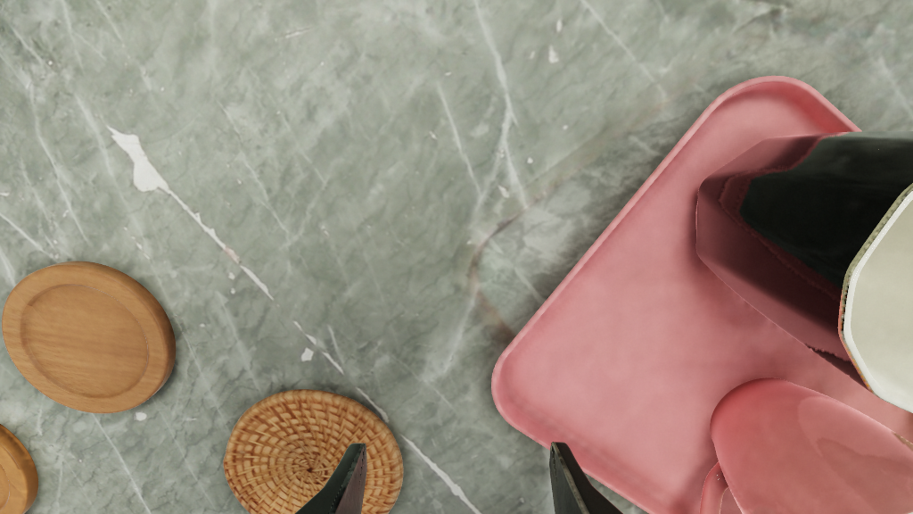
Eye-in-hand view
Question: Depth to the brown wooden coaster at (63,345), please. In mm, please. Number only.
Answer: 260

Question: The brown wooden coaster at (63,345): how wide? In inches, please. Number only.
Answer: 3.6

